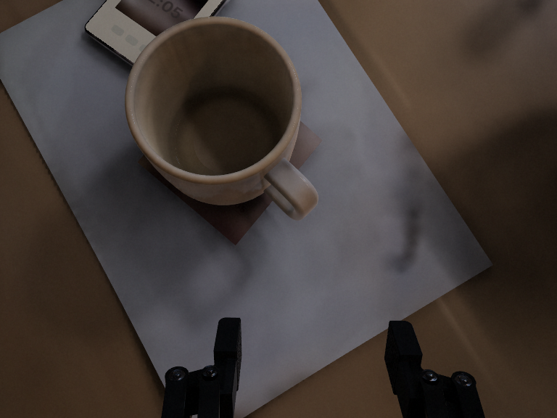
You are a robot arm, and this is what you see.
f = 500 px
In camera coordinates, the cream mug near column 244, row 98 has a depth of 32 cm.
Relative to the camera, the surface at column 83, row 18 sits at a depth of 34 cm.
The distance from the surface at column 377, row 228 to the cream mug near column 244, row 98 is 12 cm.
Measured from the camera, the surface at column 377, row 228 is 32 cm away.
